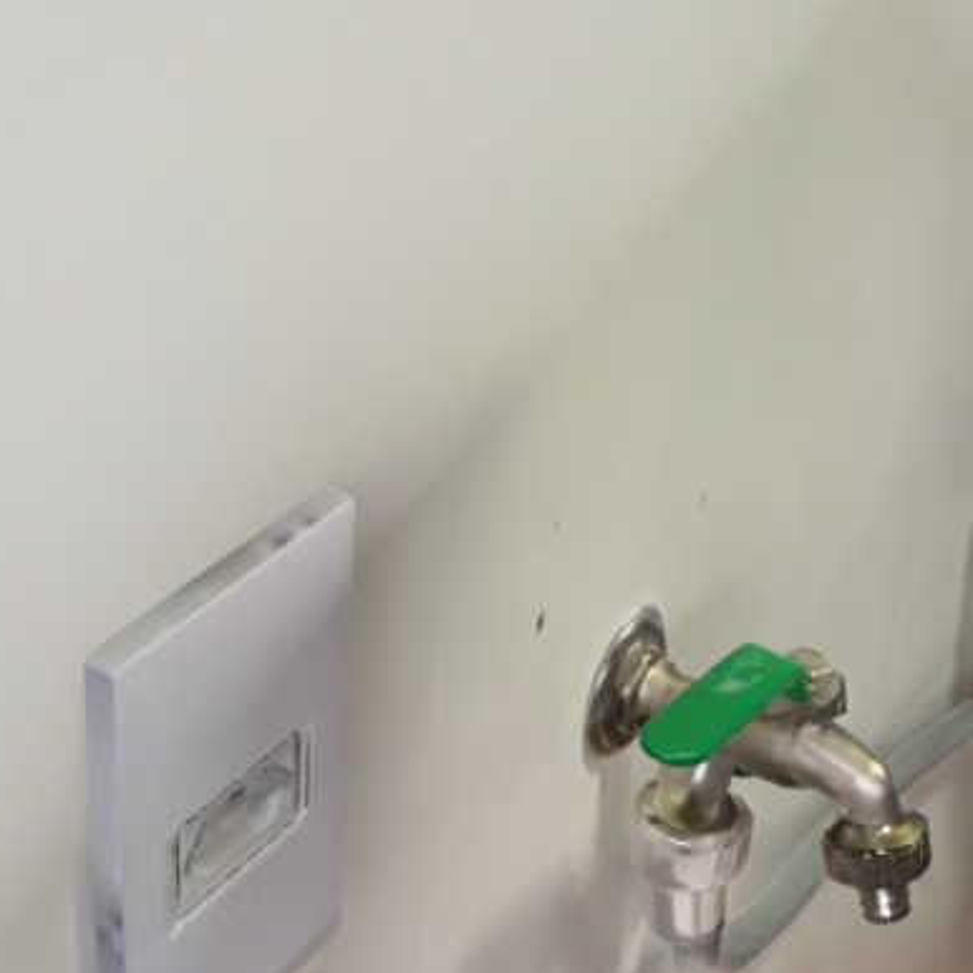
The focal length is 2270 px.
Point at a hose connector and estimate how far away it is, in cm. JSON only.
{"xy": [694, 886], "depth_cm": 65.8}
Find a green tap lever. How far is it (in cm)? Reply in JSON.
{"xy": [747, 681], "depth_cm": 57.2}
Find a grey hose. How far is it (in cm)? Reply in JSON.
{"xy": [719, 969], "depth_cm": 69.8}
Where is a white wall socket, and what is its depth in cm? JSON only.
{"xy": [187, 951], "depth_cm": 47.3}
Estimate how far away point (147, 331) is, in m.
0.402
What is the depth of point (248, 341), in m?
0.430
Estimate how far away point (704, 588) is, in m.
0.686
